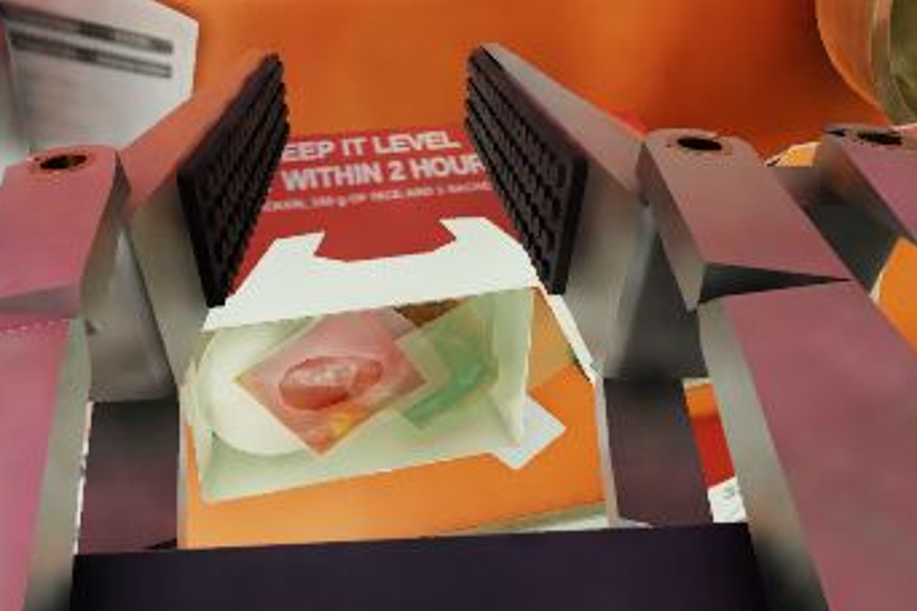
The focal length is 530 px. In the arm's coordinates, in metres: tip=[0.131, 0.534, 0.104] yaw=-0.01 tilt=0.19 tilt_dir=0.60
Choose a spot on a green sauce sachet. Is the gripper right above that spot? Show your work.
Green sauce sachet: at (497, 330)
Going straight down, the gripper lands at: (328, 53)
Gap right in the picture ≈ 0.072 m
Gap up in the picture ≈ -0.129 m
Picture right, in the arm's axes = (cos(yaw), sin(yaw)) = (cos(-0.01), sin(-0.01)) = (1.000, -0.010)
Picture up, in the arm's axes = (-sin(yaw), cos(yaw)) = (0.010, 1.000)
Move = gap right × picture right + gap up × picture up = 0.072 × (1.000, -0.010) + (-0.129) × (0.010, 1.000) = (0.071, -0.130) m
New position = tip + move = (0.131, 0.534) + (0.071, -0.130) = (0.202, 0.404) m
Length of the move = √(0.071² + (-0.130)²) = 0.148 m
Lined up (within 0.02 m)? 0.148 ≥ 0.02, so no
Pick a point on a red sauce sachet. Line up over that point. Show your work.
Red sauce sachet: at (355, 389)
Going straight down, the gripper lands at: (328, 53)
Gap right in the picture ≈ 0.000 m
Gap up in the picture ≈ -0.157 m
Picture right, in the arm's axes = (cos(yaw), sin(yaw)) = (cos(-0.01), sin(-0.01)) = (1.000, -0.010)
Picture up, in the arm's axes = (-sin(yaw), cos(yaw)) = (0.010, 1.000)
Move = gap right × picture right + gap up × picture up = 0.000 × (1.000, -0.010) + (-0.157) × (0.010, 1.000) = (-0.002, -0.157) m
New position = tip + move = (0.131, 0.534) + (-0.002, -0.157) = (0.129, 0.377) m
Length of the move = √((-0.002)² + (-0.157)²) = 0.157 m
Lined up before moving (within 0.02 m)? 0.157 ≥ 0.02, so no
